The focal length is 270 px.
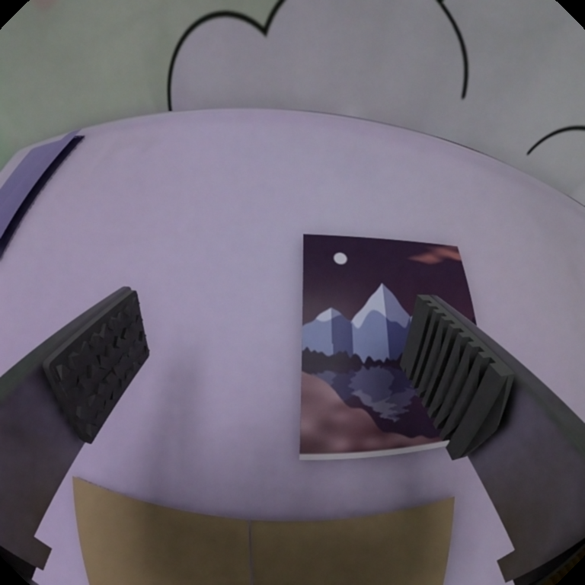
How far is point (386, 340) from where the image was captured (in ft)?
0.37

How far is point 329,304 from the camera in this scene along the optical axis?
4.69 inches

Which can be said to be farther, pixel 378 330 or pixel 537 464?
pixel 378 330

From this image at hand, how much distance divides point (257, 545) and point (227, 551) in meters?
0.01

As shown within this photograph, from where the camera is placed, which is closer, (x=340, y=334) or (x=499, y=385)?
(x=499, y=385)

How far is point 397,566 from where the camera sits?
6.9cm

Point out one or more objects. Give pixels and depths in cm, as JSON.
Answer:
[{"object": "flat purple rectangle", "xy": [50, 155], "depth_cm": 16.9}]

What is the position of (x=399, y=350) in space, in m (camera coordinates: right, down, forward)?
(0.047, 0.025, 0.111)

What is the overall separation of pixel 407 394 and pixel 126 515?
0.14m

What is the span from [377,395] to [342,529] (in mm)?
60

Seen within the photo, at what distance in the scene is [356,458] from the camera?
9.2cm

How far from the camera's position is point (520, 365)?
38mm

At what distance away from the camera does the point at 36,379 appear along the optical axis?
0.03 m

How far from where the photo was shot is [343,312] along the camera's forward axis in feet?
0.39

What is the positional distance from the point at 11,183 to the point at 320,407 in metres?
0.35

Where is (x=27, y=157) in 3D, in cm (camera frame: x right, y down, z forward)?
(-30.7, -15.7, 17.7)

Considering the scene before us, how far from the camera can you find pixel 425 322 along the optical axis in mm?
65

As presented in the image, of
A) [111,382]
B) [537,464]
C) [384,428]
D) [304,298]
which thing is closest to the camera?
[537,464]
